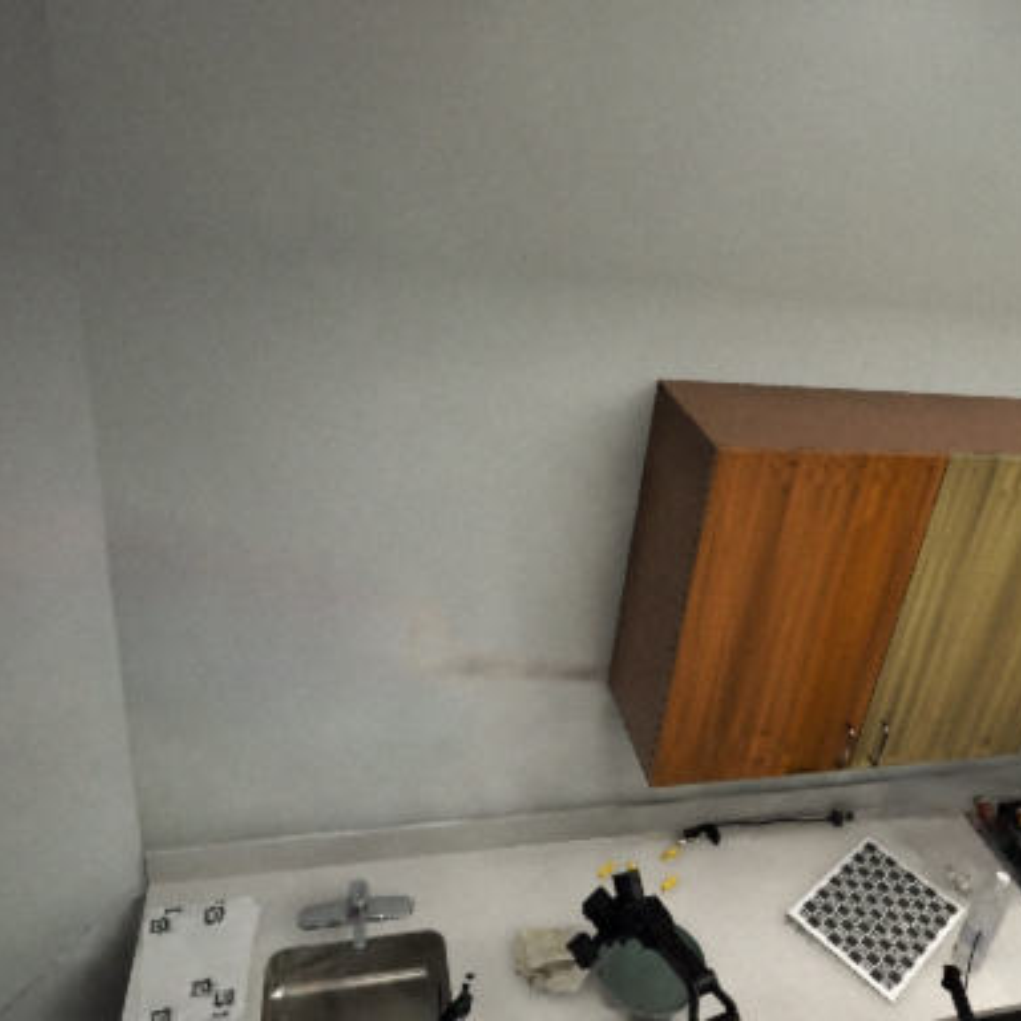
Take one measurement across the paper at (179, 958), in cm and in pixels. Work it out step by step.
Actual span ≈ 21.5 cm
Endpoints: (141, 958), (249, 958)
Span in pixels = 249 − 141 = 108 px
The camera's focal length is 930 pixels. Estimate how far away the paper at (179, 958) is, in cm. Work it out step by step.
Distance from the camera = focal length × actual span / span in pixels = 930 × 21.5 / 108 = 185.1 cm
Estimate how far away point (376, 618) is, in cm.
195.6
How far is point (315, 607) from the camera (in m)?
1.906
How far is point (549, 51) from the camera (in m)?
1.545
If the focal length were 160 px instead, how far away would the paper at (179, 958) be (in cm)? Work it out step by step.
Distance from the camera = focal length × actual span / span in pixels = 160 × 21.5 / 108 = 31.9 cm
